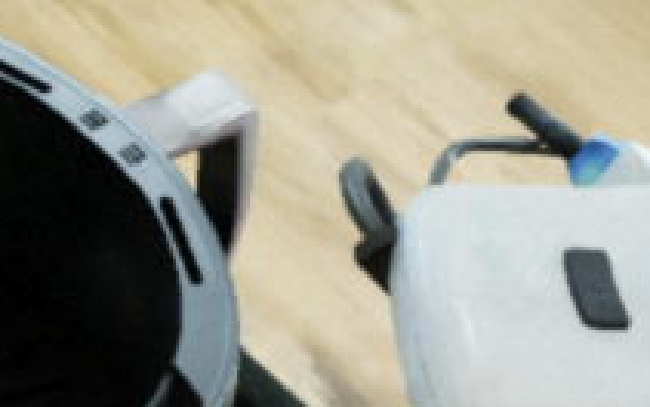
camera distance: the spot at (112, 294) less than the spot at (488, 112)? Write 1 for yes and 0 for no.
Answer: 1
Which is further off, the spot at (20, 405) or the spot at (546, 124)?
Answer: The spot at (20, 405).
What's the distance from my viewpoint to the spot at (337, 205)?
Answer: It's roughly 201.2 cm from the lens.
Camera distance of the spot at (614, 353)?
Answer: Its depth is about 23.3 cm.
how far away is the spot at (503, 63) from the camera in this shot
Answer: Its depth is about 226.2 cm.
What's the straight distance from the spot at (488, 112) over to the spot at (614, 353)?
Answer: Roughly 197.1 cm.
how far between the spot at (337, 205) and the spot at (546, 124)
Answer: Looks like 163.9 cm.
